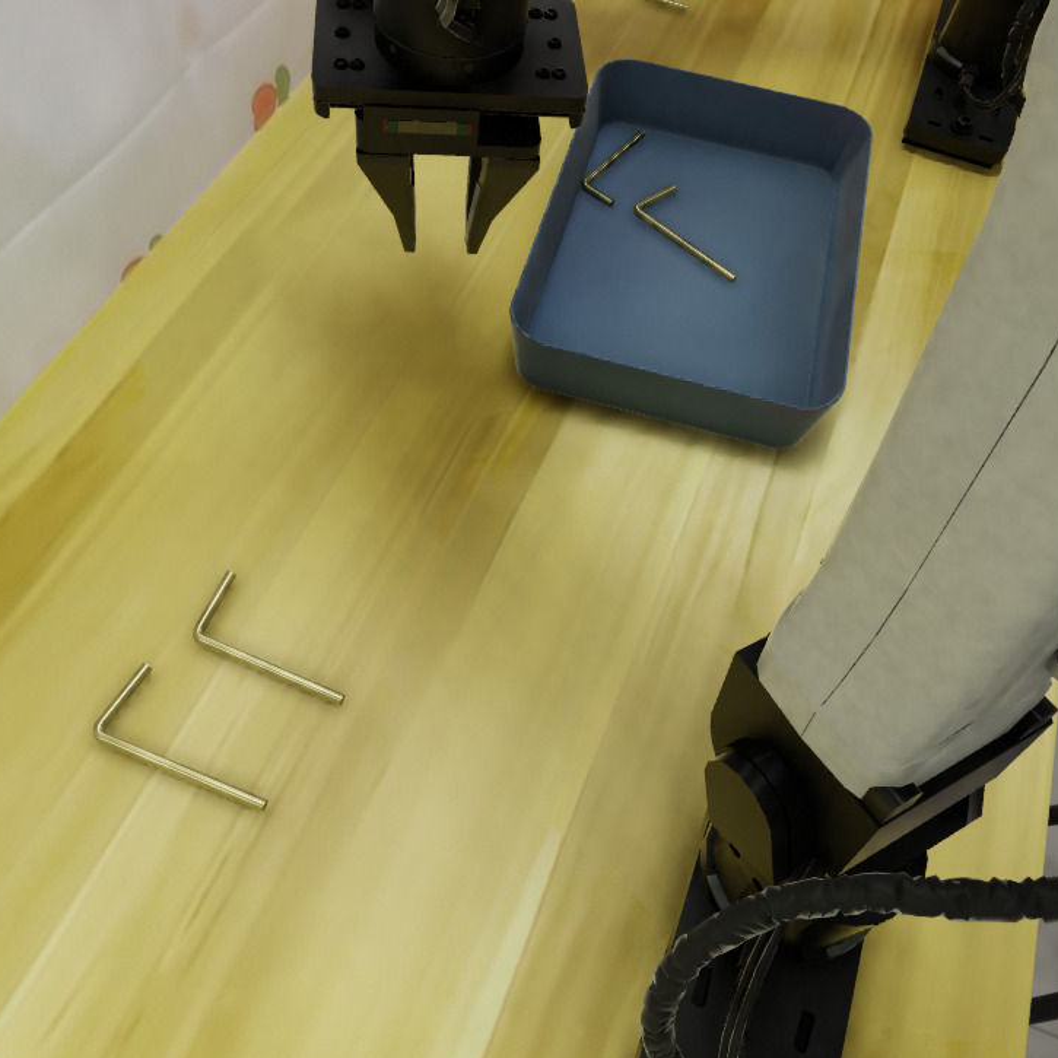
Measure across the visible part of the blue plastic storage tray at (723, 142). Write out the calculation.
Physical size ~ 18.3 cm
Edges: (545, 210), (856, 289)
Size in pixels = sqrt((856 - 545)**2 + (289 - 210)**2) = 321 px
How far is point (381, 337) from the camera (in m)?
0.545
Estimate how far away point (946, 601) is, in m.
0.208
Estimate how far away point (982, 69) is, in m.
0.667
